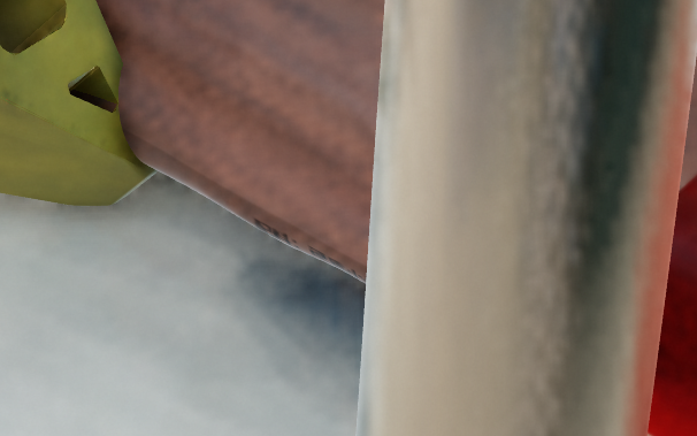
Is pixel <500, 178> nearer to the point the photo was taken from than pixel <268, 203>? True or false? True.
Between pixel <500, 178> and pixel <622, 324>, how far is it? ~20 millimetres
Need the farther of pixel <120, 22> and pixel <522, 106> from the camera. Looks like pixel <120, 22>.
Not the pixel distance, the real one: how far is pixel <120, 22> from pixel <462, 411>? Around 161 millimetres, point to point.
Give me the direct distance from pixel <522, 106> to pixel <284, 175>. My estimate is 156 millimetres.
